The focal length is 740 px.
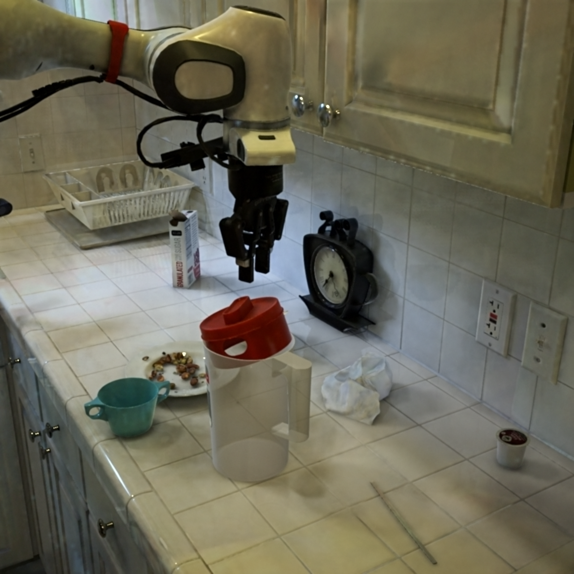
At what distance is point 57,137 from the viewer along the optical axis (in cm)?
237.3

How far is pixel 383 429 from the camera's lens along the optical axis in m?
1.211

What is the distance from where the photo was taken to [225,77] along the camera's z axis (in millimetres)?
879

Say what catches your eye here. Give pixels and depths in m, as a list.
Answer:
- granulated sugar box (188, 255): 1.752 m
- translucent jug (240, 408): 1.029 m
- dish rack (79, 197): 2.095 m
- teal cup (136, 405): 1.243 m
- white crumpled paper (356, 391): 1.245 m
- red jug lid (223, 332): 0.995 m

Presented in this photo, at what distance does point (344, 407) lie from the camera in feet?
4.089

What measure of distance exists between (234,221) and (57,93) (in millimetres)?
1607

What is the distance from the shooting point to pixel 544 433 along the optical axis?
3.867 feet

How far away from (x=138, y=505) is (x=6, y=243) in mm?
1261

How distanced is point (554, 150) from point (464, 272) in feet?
1.921

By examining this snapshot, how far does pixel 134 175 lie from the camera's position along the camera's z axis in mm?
2553

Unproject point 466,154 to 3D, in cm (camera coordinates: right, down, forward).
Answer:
(19.1, -14.2, 78.8)

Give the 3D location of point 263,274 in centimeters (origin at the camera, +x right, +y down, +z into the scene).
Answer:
(-6.0, -3.2, 186.1)

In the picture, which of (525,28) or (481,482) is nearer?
(525,28)

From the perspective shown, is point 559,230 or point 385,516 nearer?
point 385,516

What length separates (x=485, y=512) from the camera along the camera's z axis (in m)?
1.021

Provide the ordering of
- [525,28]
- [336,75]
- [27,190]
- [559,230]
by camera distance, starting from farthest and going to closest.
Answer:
[27,190]
[559,230]
[336,75]
[525,28]

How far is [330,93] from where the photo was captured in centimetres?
96.9

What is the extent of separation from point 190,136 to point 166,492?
131.2cm
